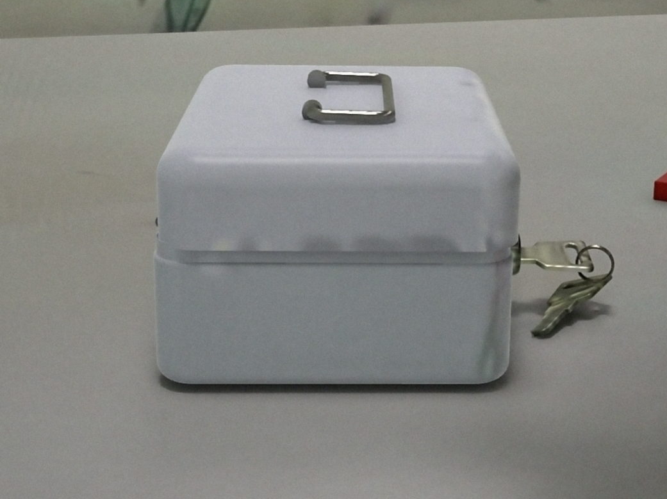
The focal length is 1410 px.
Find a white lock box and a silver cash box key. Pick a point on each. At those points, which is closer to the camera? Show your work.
White lock box: pixel (271, 185), depth ≈ 33.8 cm
Silver cash box key: pixel (558, 254), depth ≈ 41.0 cm
Comparison: 33.8 < 41.0
Closer to the camera: white lock box
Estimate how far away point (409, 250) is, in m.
0.344
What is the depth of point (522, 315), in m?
0.410
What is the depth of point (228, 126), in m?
0.364
